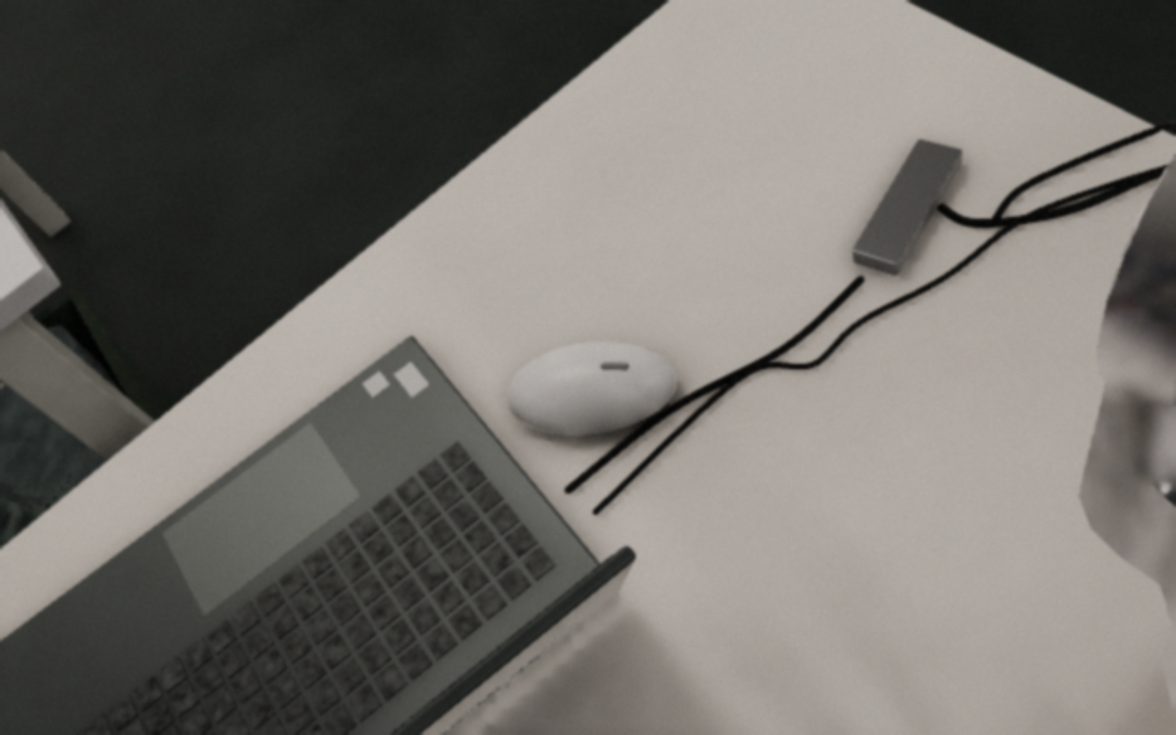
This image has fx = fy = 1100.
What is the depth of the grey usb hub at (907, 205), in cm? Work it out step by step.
Physical size ≈ 3.2 cm
Opposite edges: (886, 193), (929, 218)
Size in the image = √((929 − 886)² + (218 − 193)²) = 50 px
Distance = focal length × physical size / size in the image = 1100 × 3.2 / 50 = 70.4 cm
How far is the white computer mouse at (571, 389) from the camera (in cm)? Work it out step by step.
Physical size ≈ 10.5 cm
Opposite edges: (507, 396), (675, 379)
Size in the image = √((675 − 507)² + (396 − 379)²) = 169 px
Distance = focal length × physical size / size in the image = 1100 × 10.5 / 169 = 68.3 cm
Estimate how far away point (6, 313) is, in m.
0.90
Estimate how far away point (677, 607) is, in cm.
60.2
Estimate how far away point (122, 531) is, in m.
0.73
